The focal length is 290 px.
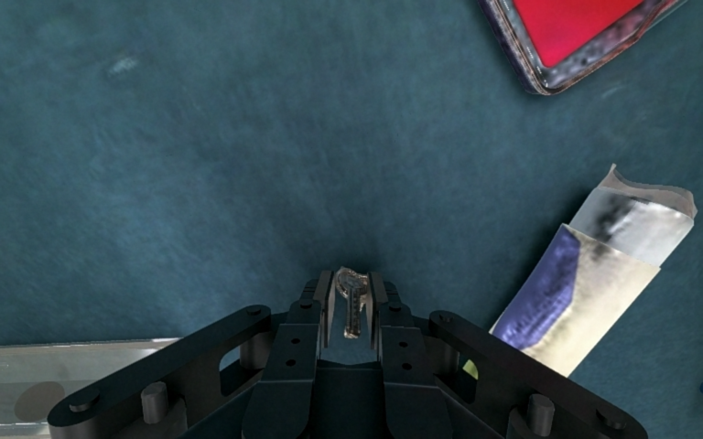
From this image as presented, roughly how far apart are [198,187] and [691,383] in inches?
12.63

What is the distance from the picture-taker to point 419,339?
0.082 meters

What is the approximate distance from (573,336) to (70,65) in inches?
10.03

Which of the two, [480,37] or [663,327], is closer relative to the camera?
[480,37]

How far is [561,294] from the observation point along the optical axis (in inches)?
5.04

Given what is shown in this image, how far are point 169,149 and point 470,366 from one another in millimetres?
195

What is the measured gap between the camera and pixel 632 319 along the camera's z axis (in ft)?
0.549

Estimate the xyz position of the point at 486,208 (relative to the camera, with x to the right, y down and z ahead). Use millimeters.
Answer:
(69, -6, 147)

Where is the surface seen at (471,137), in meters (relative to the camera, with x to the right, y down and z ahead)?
(0.057, -0.039, 0.135)

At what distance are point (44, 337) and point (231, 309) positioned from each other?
12.3 centimetres

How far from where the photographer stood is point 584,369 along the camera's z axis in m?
0.180

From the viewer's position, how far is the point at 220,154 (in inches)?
5.51

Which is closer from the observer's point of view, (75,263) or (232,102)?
(232,102)

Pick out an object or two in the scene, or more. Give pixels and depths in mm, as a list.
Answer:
- silver keys (356,291): 148 mm
- long white cylinder (629,222): 114 mm

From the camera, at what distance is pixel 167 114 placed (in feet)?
0.441

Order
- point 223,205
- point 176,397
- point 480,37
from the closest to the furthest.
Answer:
1. point 176,397
2. point 480,37
3. point 223,205

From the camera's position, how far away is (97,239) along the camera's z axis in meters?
0.156

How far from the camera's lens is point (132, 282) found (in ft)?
0.541
